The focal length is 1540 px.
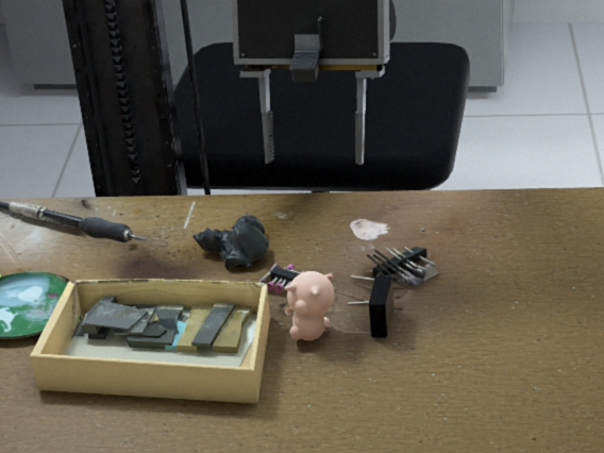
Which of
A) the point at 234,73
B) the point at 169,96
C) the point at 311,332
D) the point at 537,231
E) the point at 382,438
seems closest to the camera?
the point at 382,438

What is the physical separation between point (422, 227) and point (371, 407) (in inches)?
13.18

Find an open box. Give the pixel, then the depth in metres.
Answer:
(213,387), 1.505 metres

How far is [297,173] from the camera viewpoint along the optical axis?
2.547m

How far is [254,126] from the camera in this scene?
2.644m

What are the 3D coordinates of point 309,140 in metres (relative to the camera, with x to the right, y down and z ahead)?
(0.013, -0.143, 2.581)

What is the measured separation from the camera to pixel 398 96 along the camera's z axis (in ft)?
8.852

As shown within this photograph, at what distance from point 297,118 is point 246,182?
0.534ft

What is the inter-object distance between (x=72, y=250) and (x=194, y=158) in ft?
2.654

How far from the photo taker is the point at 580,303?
1607 millimetres

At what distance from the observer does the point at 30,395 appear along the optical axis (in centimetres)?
154.7

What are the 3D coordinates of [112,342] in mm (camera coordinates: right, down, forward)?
(-198, 121, 1606)

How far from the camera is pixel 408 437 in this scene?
1.443m

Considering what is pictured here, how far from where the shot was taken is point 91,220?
5.865 feet

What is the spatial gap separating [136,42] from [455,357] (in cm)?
95.8

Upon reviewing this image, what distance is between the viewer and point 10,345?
5.333ft

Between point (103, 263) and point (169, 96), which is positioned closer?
point (103, 263)

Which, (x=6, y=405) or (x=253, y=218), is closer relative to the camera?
(x=6, y=405)
